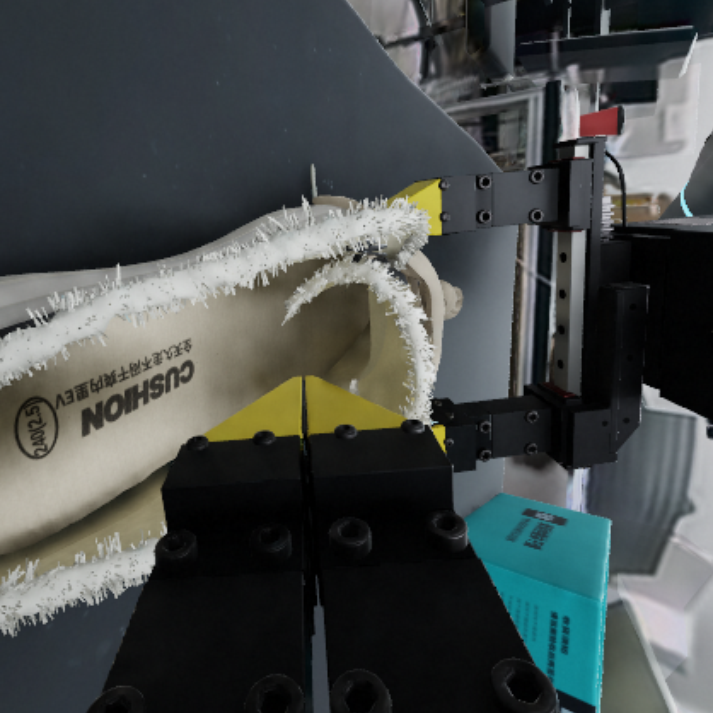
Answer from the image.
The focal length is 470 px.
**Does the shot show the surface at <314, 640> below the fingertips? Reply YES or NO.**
YES

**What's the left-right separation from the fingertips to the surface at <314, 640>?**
right 0.3 inches

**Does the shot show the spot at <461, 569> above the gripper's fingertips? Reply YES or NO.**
NO

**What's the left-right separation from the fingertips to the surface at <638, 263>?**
right 5.1 inches

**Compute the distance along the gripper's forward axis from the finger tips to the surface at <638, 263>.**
2.9 inches

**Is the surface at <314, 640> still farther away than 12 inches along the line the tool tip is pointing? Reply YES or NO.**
NO

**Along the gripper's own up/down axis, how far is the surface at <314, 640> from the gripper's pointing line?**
down 8.6 inches

